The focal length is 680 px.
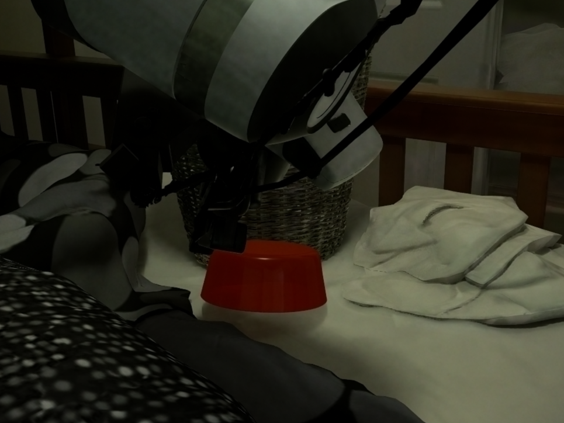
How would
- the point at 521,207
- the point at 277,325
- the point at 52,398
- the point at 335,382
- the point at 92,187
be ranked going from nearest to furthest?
the point at 52,398 → the point at 335,382 → the point at 277,325 → the point at 92,187 → the point at 521,207

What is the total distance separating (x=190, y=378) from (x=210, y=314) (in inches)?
16.61

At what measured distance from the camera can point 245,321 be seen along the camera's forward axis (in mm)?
653

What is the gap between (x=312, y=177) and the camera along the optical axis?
0.447 metres

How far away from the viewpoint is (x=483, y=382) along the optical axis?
0.569 meters

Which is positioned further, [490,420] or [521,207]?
[521,207]

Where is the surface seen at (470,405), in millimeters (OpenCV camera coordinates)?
(151, 156, 543)

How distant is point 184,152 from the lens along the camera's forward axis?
0.450 metres

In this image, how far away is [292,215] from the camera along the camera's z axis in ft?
2.356

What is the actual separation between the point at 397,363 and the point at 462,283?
12.9cm

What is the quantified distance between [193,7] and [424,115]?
648 mm

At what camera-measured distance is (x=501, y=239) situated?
2.318 feet

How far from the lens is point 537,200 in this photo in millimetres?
871

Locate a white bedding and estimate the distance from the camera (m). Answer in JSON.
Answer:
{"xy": [469, 248], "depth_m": 0.685}

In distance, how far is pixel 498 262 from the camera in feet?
2.211

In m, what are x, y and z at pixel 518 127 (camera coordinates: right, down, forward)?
(0.298, -0.106, 0.850)

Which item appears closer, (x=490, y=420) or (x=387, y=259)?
(x=490, y=420)

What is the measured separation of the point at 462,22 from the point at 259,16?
0.099 meters
